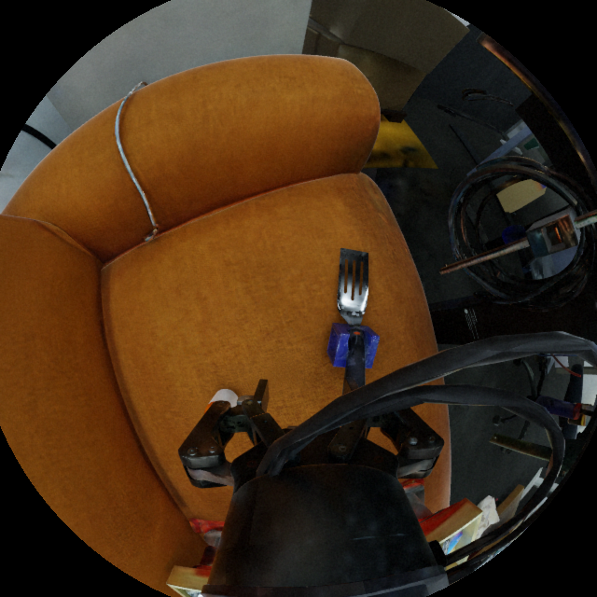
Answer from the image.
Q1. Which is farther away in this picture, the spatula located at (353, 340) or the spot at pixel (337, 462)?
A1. Looks like the spatula located at (353, 340).

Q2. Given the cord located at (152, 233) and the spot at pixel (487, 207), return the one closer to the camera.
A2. Closer: the cord located at (152, 233)

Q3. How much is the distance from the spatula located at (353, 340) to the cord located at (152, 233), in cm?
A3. The distance is about 32.9 centimetres.

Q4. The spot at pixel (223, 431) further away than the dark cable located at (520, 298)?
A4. nope

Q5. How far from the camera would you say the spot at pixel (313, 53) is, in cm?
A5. Close to 58.0 centimetres.

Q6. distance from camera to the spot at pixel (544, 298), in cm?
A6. Roughly 12.5 centimetres from the viewpoint.

